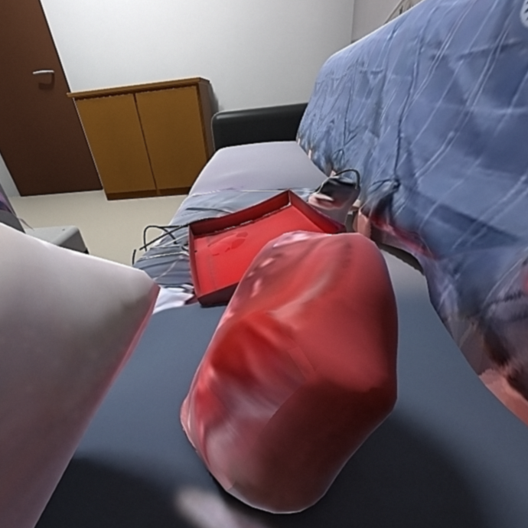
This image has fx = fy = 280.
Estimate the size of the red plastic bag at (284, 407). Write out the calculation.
Actual size ~ 15.4 cm
Edges: (239, 499), (369, 239)
Size in the image = sqrt((369 - 239)**2 + (499 - 239)**2) = 291 px
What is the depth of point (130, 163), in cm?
224.3
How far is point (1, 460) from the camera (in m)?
0.071
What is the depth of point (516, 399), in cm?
22.6
